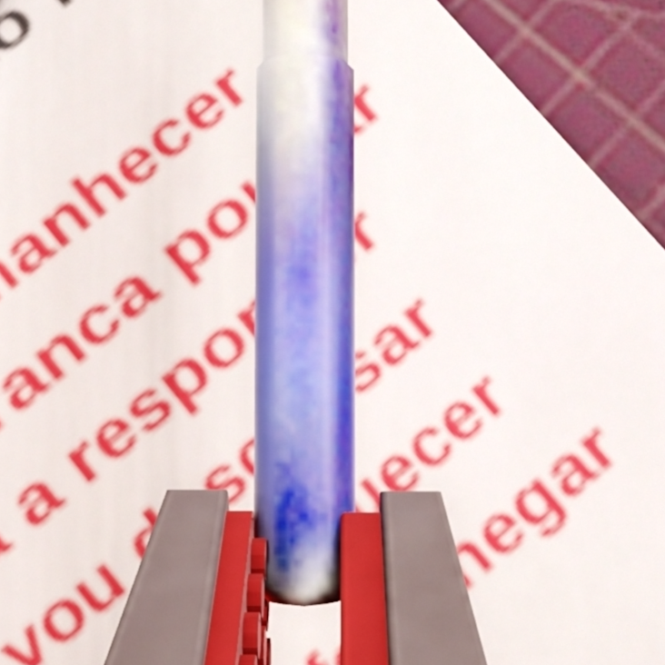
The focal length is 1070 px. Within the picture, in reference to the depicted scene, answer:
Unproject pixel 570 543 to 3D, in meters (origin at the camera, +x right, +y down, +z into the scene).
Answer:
(0.030, 0.027, 0.137)

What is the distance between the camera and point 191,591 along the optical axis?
0.236 feet

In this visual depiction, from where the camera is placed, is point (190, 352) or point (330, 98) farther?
point (190, 352)

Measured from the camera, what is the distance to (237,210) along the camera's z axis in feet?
0.47

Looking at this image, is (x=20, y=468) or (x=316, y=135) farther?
(x=20, y=468)

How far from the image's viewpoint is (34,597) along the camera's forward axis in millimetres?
139

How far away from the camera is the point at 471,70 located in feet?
0.48

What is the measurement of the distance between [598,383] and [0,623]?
83 millimetres

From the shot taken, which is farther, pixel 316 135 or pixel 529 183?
pixel 529 183

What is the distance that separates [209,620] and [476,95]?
95mm

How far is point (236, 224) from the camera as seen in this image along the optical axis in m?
0.14

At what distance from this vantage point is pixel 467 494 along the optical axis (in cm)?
13.8

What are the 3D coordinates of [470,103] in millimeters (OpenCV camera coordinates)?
(19, -31, 145)

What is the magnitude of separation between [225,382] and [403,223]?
0.03 metres

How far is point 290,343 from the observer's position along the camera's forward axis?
81mm

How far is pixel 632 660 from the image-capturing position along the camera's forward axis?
13.5cm

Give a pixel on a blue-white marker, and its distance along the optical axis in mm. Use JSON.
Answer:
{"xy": [303, 576], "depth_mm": 79}
